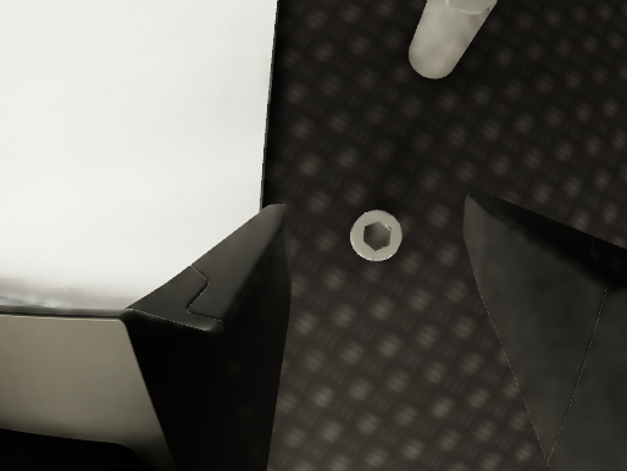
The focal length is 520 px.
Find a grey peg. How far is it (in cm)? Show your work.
Position in the image: (455, 25)
Opposite edges: (425, 6), (476, 31)
Size in pixels = √((476 − 425)² + (31 − 6)²) = 57 px
Real size ≈ 1.5 cm
Depth = focal length × real size ÷ size in pixels = 520 × 1.5 ÷ 57 = 13.7 cm
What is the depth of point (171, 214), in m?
0.153
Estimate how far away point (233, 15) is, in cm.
16.3
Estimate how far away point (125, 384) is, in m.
0.037
